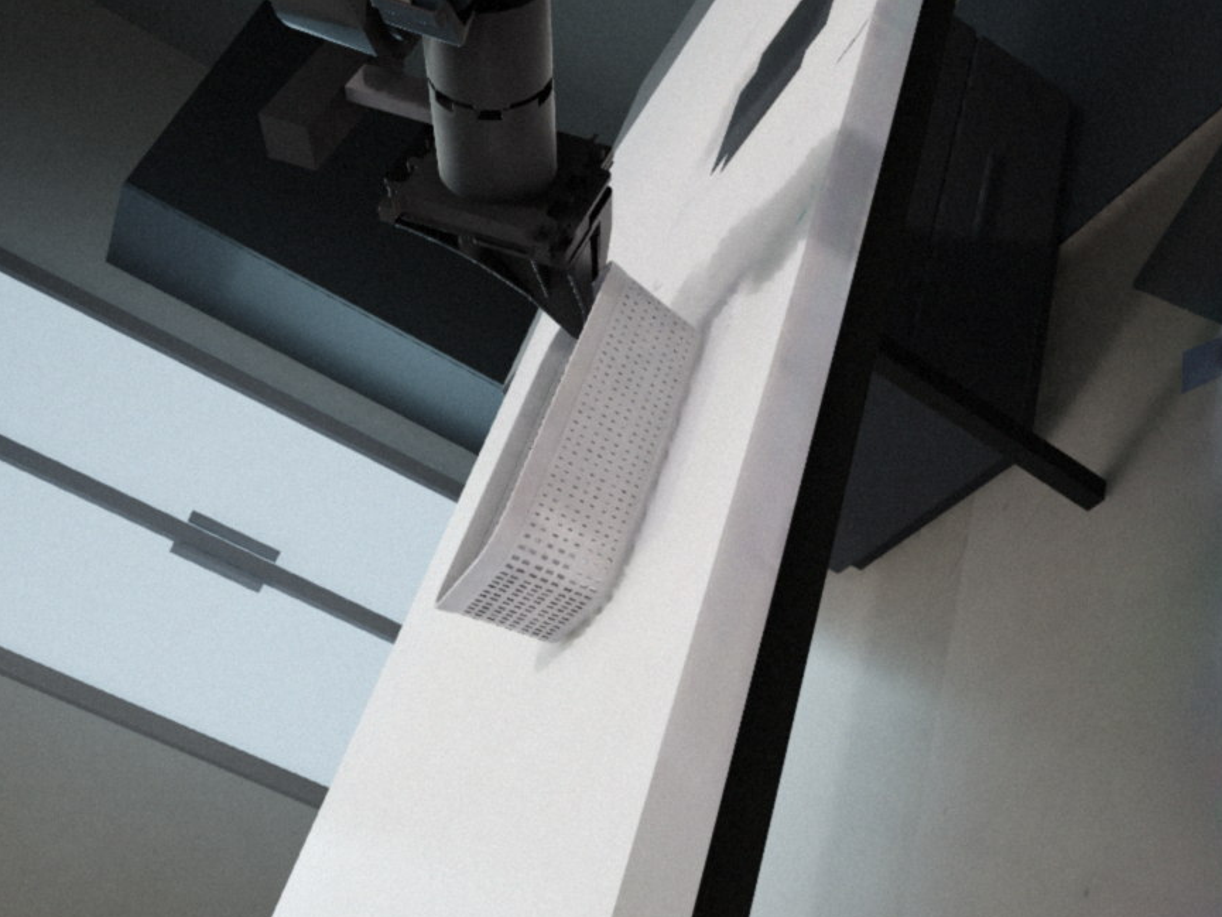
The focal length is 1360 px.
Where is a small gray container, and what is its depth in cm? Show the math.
Position in the image: (581, 454)
Opposite edges: (508, 629), (656, 298)
Size in the image = sqrt((656 - 508)^2 + (629 - 298)^2) = 363 px
Actual size: about 18.0 cm
Depth = focal length * actual size / size in the image = 1360 * 18.0 / 363 = 67.4 cm
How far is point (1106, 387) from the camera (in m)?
1.92
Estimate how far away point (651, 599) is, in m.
0.55
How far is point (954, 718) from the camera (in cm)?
185.1
